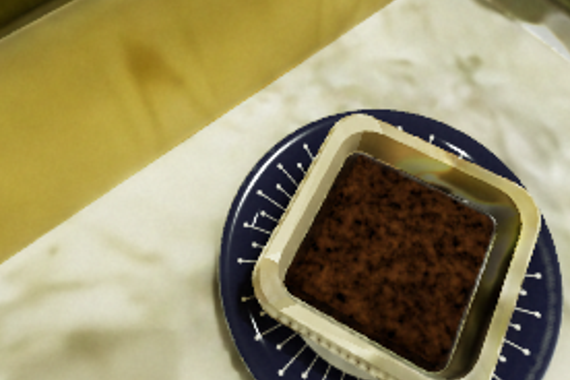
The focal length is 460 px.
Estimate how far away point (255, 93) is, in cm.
25.8
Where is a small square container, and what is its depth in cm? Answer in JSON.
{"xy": [385, 213], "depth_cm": 19.0}
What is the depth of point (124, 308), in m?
0.21
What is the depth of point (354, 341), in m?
0.16
